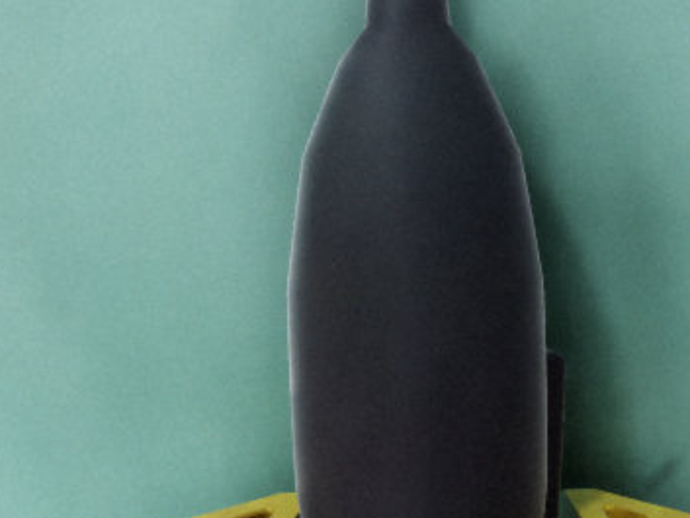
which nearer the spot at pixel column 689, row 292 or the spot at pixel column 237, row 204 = The spot at pixel column 689, row 292.
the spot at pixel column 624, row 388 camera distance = 81 mm.
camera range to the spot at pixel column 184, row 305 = 104 mm.
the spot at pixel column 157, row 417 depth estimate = 110 mm.
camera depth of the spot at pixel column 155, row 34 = 98 mm.
